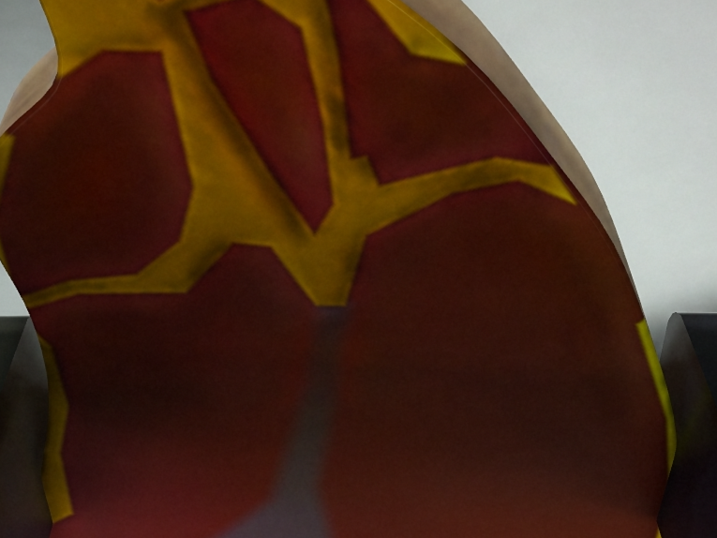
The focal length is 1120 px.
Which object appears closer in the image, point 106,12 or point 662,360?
point 106,12

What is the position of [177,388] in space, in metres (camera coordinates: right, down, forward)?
(-0.016, 0.011, 0.101)

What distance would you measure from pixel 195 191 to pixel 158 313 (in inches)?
0.53

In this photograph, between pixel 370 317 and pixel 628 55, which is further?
pixel 628 55

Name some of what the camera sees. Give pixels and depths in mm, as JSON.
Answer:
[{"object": "toy steak", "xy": [258, 341], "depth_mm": 98}]

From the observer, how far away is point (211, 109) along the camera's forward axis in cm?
8.3

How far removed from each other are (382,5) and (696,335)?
0.047 metres

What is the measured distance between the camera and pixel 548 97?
0.184 meters

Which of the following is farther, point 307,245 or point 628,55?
point 628,55

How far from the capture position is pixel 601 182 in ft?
0.638

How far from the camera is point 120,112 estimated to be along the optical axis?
8.3cm

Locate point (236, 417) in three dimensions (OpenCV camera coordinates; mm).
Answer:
(-11, 14, 104)

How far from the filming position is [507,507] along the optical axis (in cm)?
11.3

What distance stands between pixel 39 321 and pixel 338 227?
28mm

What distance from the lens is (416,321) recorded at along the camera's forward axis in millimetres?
97

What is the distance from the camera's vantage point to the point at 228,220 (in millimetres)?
89

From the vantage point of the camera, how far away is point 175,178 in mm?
87

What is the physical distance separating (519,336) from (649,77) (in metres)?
0.098
